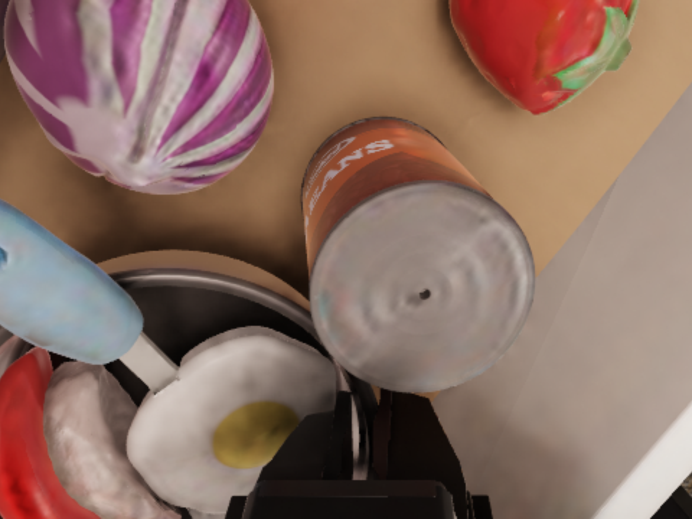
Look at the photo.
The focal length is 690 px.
Input: Could you estimate how far the orange can at (415, 290) is from the camera? Round it.
Output: 13 cm
Input: What is the depth value of the spot at (552, 400)? Round it.
Output: 17 cm
Input: How far is the spot at (552, 400) away from the orange can at (415, 290)? Round it.
Output: 6 cm
Input: Give the 3D distance separating the spot at (186, 124) and the spot at (211, 296). Round it.
Output: 5 cm
Input: Quick one: depth of the spot at (211, 296)? Round it.
Output: 17 cm
Input: Which of these two is further from the camera: the spot at (208, 500), the spot at (163, 39)?
Output: the spot at (208, 500)
